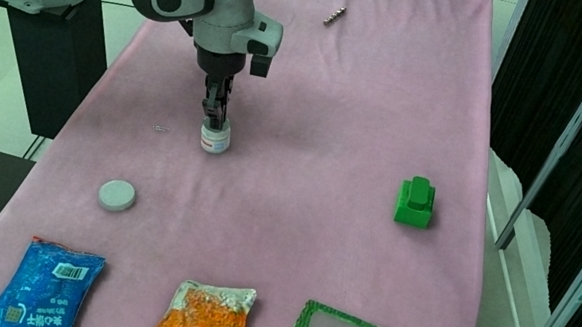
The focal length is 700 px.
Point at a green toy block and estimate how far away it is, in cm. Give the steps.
Position in the image: (414, 198)
Edge pixels: (409, 225), (421, 176)
Size in the image = sqrt((421 - 409)^2 + (225 - 176)^2) = 50 px
Physical size ≈ 8.0 cm
Distance = focal length * physical size / size in the image = 700 * 8.0 / 50 = 112.0 cm
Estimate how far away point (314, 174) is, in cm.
117.7
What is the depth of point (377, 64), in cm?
141.4
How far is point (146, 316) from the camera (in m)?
0.951
